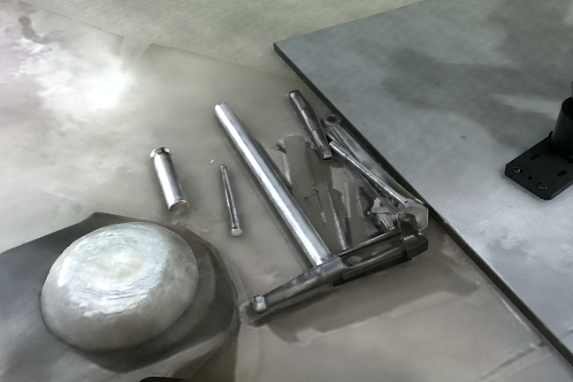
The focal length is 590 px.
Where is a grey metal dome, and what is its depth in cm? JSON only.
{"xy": [98, 276], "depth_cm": 62.0}
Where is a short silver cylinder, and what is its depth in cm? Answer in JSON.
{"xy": [176, 205], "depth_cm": 74.7}
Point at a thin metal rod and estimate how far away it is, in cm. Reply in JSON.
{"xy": [236, 229], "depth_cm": 71.9}
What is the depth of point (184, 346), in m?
0.60
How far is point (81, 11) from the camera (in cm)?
116.9
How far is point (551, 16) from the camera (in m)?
1.02
